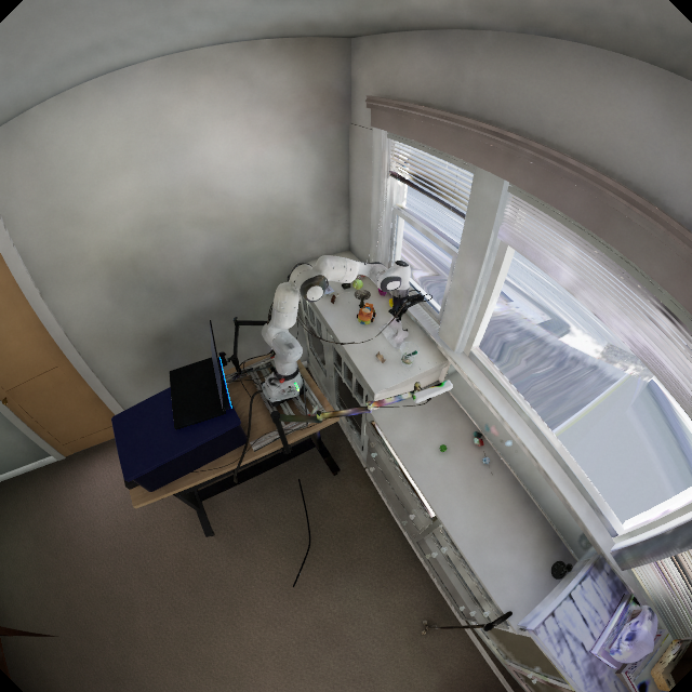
The window sill at x=503, y=409 appears at a camera distance of 1.34 m.
The point at x=171, y=168 appears at a camera distance of 1.37 m.
The point at x=487, y=34 appears at a camera distance of 0.66 m.
The laptop at x=208, y=398 appears at a camera distance of 1.45 m.
The point at x=216, y=157 appears at a camera distance of 1.45 m.
The point at x=231, y=51 appears at a camera distance of 1.07 m.
